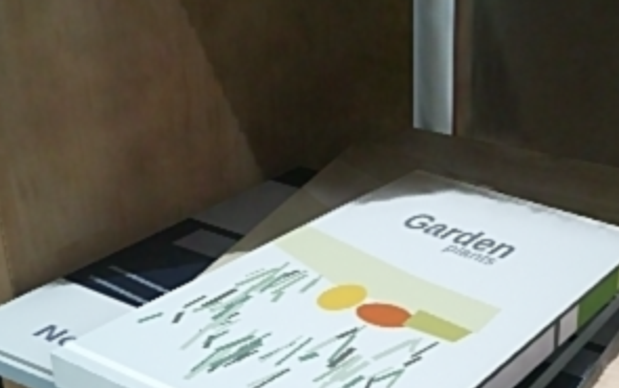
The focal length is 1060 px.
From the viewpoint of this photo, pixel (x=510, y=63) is 68 centimeters away.
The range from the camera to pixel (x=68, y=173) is 45 centimeters.
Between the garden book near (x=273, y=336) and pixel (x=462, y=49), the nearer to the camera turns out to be the garden book near (x=273, y=336).
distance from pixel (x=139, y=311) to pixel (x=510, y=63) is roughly 37 centimeters
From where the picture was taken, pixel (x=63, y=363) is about 35 centimeters away.
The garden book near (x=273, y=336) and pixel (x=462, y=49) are 36 centimeters apart.
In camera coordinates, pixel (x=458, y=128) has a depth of 69 centimeters.
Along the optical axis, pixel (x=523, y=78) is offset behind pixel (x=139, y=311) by 30 centimeters.
